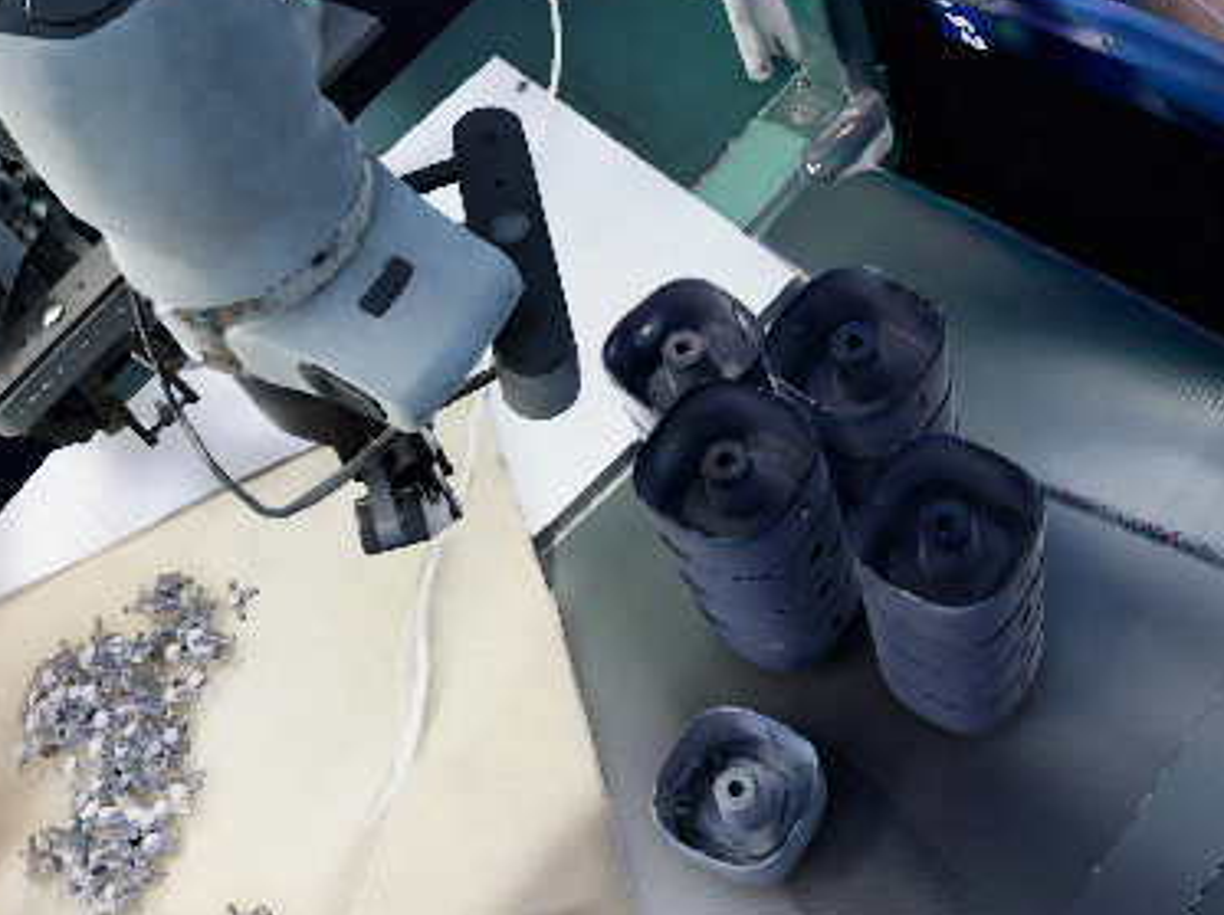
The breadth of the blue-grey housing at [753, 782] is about 8.7 cm.
